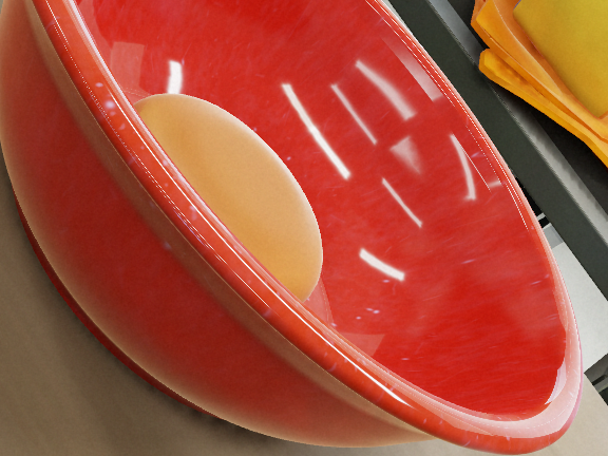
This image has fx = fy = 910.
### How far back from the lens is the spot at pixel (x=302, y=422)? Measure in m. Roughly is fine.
Roughly 0.16 m.

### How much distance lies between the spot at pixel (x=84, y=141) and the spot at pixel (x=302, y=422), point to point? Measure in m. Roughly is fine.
Roughly 0.06 m.

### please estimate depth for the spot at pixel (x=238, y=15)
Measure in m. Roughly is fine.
Roughly 0.25 m.

